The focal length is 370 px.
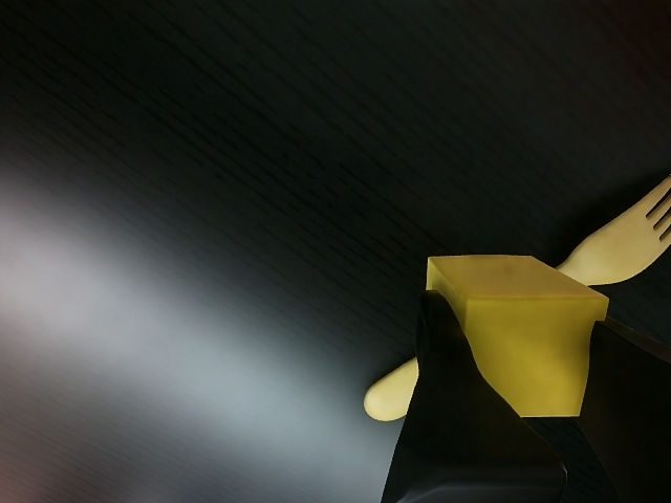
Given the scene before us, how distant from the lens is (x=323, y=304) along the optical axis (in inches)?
6.17

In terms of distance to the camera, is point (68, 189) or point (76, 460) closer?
point (68, 189)

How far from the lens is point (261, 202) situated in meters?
0.14

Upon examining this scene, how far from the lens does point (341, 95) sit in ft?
0.44

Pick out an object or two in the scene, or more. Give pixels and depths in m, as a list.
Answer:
- yellow fork [620,252]: 0.139 m

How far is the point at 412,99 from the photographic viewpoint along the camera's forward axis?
13.4cm

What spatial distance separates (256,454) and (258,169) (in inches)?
5.30

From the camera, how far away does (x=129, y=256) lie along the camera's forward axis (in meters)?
0.15

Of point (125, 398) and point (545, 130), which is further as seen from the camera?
point (125, 398)

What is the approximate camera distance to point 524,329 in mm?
89

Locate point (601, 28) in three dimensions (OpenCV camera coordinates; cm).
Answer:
(9.2, -7.7, 12.9)

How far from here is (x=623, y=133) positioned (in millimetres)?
139

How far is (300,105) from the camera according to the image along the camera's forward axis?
0.438 feet

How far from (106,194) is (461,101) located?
137 mm

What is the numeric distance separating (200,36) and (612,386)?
6.15 inches

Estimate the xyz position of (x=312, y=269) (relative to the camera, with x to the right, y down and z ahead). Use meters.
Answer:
(-0.009, 0.008, 0.152)

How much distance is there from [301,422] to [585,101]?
0.580 feet

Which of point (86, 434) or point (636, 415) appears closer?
point (636, 415)
